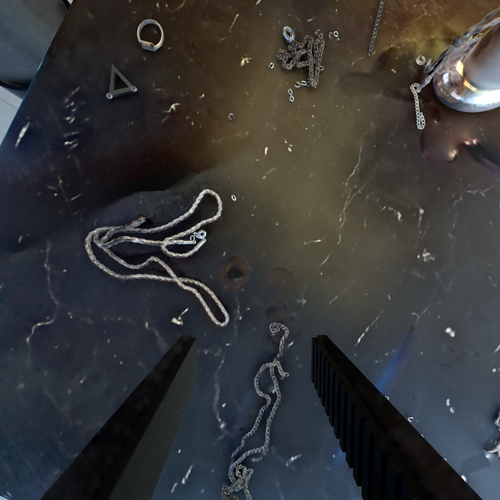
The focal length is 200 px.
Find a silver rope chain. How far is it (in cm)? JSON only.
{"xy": [130, 226], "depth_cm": 12.3}
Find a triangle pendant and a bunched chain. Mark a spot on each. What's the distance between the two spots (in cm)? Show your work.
Triangle pendant: at (113, 90), depth ≈ 13.8 cm
Bunched chain: at (278, 53), depth ≈ 13.7 cm
Gap across the image ≈ 11.7 cm
Depth gap = 13.8 − 13.7 = 0.1 cm
Total distance = √(gap across the image² + depth gap²) = √(11.7² + 0.1²) = 11.7 cm
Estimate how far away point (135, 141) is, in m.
0.142
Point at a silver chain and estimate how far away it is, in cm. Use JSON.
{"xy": [241, 483], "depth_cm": 14.6}
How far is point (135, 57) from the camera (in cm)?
13.9
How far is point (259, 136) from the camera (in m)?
0.142
